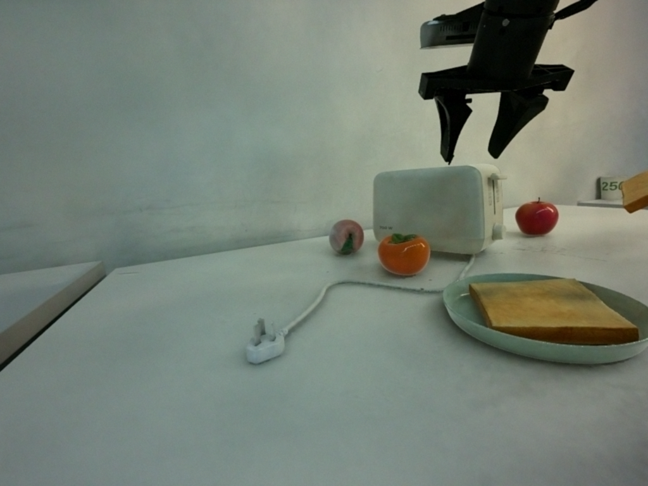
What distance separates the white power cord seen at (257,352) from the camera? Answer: 29.4 cm.
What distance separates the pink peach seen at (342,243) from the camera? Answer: 64.8 cm.
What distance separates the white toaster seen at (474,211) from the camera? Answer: 52.7 cm.
